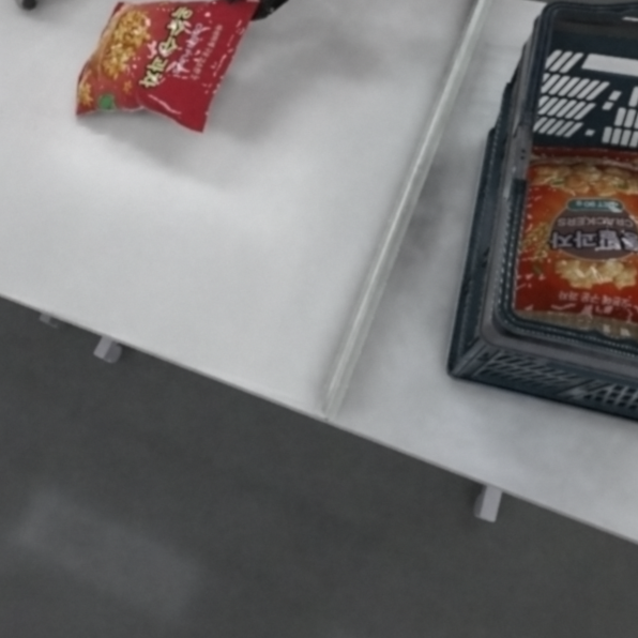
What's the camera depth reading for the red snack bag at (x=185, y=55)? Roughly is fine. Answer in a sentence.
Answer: Seen from the camera, the red snack bag at (x=185, y=55) lies at a depth of 53 centimeters.
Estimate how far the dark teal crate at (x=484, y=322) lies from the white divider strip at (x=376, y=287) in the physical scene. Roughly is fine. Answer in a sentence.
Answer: Between the white divider strip at (x=376, y=287) and the dark teal crate at (x=484, y=322), the distance is 17 centimeters.
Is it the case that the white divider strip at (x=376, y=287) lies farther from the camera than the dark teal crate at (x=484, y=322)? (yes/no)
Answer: yes
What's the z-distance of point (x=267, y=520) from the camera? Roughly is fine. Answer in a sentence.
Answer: In this image, the depth of point (x=267, y=520) is roughly 115 centimeters.
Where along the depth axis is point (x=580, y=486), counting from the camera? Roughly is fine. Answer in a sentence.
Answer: In this image, the depth of point (x=580, y=486) is roughly 45 centimeters.
